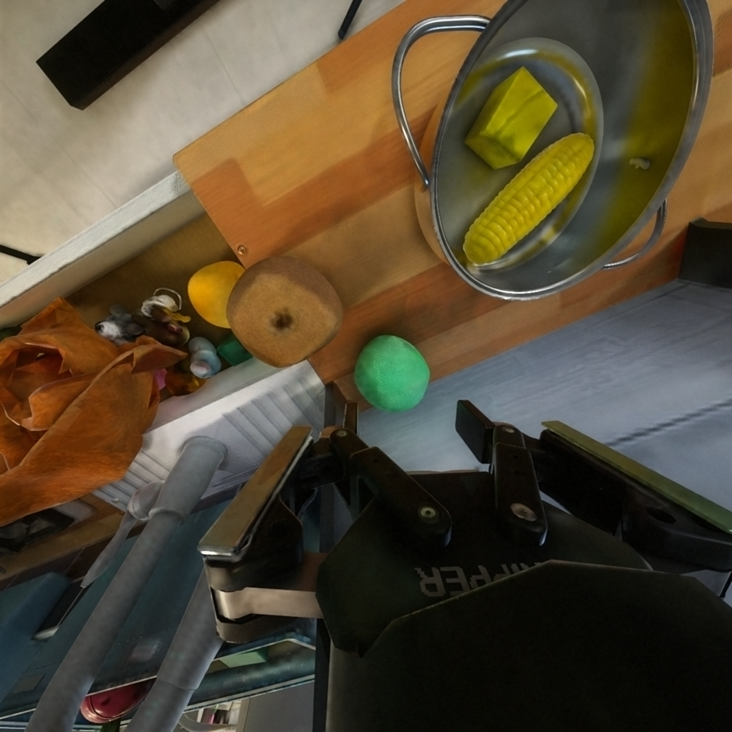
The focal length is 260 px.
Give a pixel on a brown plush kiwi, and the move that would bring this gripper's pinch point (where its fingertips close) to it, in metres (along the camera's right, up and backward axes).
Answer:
(295,327), offset (-0.072, 0.054, 0.004)

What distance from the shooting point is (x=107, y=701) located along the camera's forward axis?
192mm

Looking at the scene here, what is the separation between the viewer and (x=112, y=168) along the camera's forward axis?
590mm

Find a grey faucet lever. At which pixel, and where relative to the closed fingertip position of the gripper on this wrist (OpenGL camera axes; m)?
(143, 496), offset (-0.237, -0.095, -0.071)

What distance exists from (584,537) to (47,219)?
108.7 cm

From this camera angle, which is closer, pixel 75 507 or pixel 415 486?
pixel 415 486

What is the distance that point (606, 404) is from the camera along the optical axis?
176 millimetres

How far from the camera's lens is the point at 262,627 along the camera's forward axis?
0.218 ft

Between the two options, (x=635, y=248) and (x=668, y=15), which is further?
(x=635, y=248)

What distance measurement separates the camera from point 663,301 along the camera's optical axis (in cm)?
22.2

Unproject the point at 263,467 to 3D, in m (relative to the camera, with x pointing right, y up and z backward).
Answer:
(-0.035, -0.035, -0.088)

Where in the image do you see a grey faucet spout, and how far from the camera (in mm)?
(86, 657), 150 mm

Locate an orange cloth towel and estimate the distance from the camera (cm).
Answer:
[61, 408], 21.7 cm

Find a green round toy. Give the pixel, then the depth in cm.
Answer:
(397, 372), 19.6 cm

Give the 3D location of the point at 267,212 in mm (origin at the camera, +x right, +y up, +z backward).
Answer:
(-70, 108, -181)

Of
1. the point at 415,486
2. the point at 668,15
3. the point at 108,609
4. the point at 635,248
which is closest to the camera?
the point at 415,486

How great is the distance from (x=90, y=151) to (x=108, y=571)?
0.837 m

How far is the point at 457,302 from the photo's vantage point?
227 millimetres

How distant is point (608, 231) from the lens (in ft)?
0.530

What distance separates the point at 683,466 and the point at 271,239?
0.285 metres

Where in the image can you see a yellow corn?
(560, 160)

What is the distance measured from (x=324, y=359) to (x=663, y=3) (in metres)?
0.262

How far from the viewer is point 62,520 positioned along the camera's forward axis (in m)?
0.301
